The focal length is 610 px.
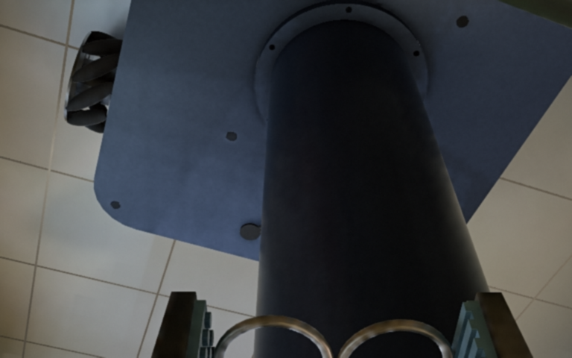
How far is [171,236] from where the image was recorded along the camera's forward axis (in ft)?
2.690

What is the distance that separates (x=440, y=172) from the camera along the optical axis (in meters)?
0.449

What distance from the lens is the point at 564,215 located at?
3.790 ft

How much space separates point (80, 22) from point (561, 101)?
2.581ft

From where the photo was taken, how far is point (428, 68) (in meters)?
0.669

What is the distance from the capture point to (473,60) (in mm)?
663

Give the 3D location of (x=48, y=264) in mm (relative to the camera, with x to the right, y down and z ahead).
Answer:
(-485, 174, 1242)

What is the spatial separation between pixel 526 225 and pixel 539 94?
0.548 m

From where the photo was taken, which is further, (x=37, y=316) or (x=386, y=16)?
(x=37, y=316)

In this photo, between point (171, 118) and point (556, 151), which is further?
point (556, 151)

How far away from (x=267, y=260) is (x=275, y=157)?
112mm

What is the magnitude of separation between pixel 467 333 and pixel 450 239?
27.1 cm

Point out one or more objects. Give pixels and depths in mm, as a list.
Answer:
- small scissors (312,334): 118 mm

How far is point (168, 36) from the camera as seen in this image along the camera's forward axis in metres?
0.650

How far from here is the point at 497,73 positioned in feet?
2.207

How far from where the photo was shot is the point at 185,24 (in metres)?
0.641

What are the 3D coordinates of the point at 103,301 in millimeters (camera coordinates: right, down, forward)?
(-394, 264, 1307)

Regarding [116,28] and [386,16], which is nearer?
[386,16]
